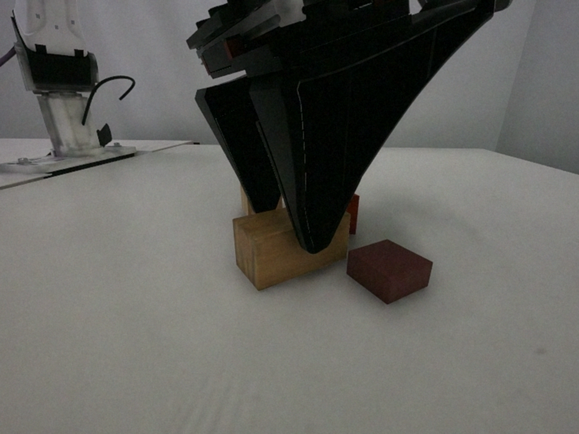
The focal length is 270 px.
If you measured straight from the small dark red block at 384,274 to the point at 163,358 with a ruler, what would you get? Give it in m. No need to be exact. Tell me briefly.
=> Roughly 0.10 metres in a straight line.
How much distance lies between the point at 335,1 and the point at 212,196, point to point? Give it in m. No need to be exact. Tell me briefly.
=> approx 0.21 metres
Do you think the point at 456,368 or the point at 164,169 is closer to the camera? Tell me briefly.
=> The point at 456,368 is closest.
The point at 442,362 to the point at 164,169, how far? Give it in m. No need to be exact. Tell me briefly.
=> It's about 0.41 metres.
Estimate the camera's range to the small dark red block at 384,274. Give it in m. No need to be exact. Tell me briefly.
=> Roughly 0.12 metres.
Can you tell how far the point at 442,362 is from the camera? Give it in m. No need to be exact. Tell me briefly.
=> Approximately 0.10 metres.
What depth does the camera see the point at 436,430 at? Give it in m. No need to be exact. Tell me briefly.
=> 0.08 metres, roughly.
